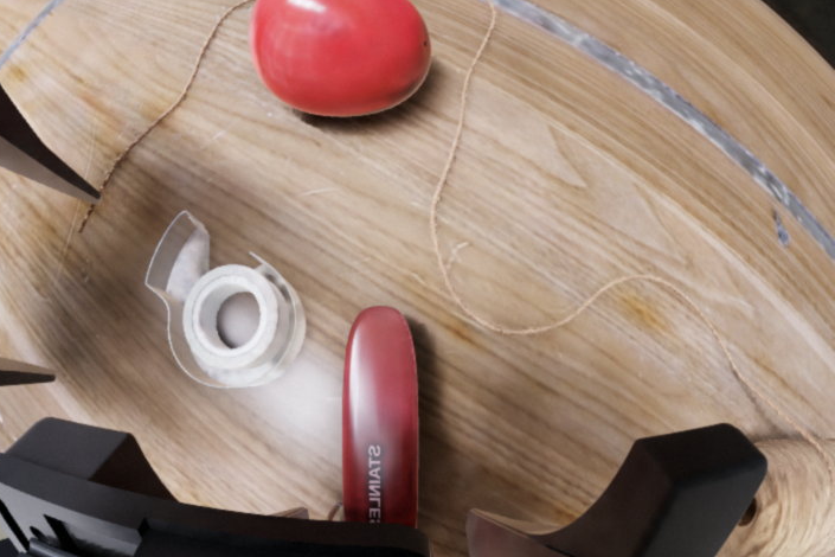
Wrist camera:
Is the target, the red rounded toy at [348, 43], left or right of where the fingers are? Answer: left
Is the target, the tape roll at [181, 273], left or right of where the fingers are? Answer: left
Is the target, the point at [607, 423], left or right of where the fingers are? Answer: right
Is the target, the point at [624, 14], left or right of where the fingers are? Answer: right
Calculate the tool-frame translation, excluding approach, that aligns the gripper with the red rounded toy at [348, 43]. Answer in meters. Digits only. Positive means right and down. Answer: -0.018, -0.172
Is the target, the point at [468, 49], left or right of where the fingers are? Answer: right
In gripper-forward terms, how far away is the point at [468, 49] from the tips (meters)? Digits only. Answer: 0.146
